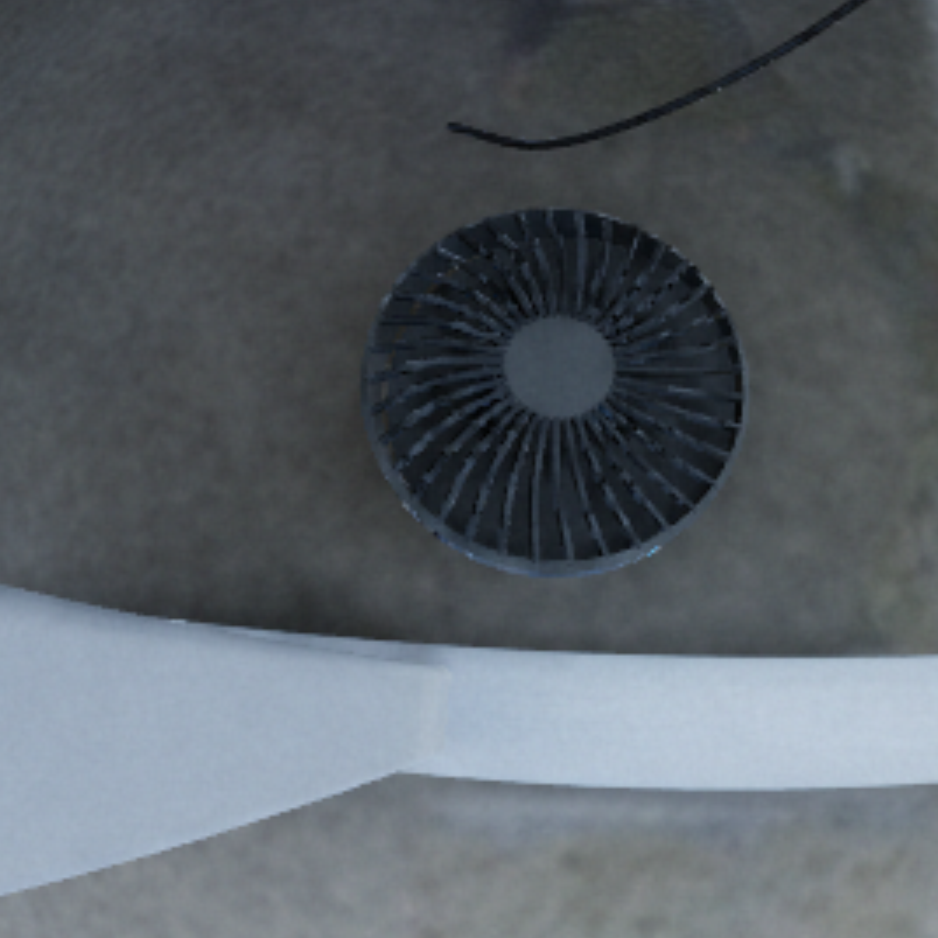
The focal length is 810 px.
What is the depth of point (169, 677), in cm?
14.5
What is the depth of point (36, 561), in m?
0.494
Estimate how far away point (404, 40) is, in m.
0.594
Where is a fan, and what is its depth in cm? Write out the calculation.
Position in the image: (509, 386)
Opposite edges: (360, 392), (749, 392)
Size in the image = 749 - 360 = 389 px
Physical size ≈ 20.6 cm
Distance from the camera = focal length * physical size / size in the image = 810 * 20.6 / 389 = 42.9 cm
